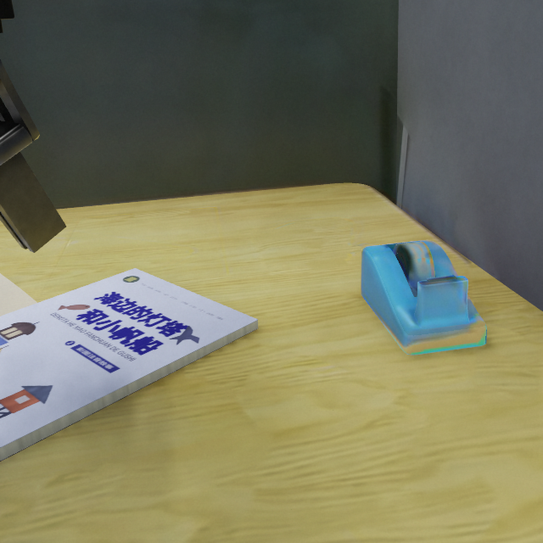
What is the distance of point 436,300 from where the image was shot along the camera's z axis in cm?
40.2

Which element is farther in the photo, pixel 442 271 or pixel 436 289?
pixel 442 271

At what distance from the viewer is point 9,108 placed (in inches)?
11.81

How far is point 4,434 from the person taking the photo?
0.34m

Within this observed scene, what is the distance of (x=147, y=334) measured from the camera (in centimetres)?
43.3

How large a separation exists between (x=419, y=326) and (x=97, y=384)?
19.9cm

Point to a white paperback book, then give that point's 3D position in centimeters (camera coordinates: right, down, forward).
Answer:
(163,327), at (-7.4, 3.8, 44.3)

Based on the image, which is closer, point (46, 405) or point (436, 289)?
point (46, 405)

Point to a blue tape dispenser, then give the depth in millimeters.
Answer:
[422,318], 404 millimeters

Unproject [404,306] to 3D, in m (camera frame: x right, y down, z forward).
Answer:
(0.086, 0.023, 0.421)

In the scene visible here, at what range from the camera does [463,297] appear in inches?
15.90

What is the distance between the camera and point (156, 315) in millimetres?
460

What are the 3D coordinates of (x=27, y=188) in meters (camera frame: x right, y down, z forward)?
(-0.126, -0.043, 0.335)

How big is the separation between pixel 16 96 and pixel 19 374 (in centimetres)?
17.5

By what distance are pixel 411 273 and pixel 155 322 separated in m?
0.18

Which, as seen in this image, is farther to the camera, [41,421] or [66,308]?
[66,308]

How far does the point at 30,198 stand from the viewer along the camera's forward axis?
338 millimetres

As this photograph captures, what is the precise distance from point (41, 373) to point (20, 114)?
6.47 inches

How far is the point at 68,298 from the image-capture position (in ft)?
1.61
